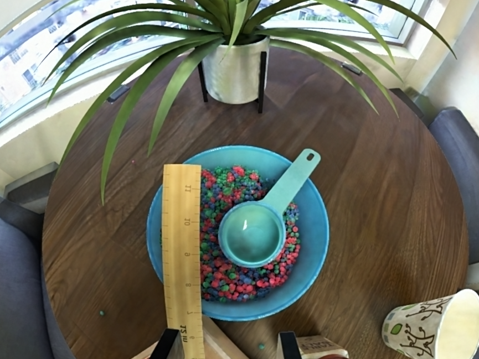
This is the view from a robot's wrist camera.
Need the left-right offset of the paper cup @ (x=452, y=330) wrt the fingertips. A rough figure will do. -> 0.25 m to the right
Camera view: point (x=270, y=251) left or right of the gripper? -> right
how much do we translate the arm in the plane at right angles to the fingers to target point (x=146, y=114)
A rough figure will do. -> 0.17 m to the left, 0.20 m up
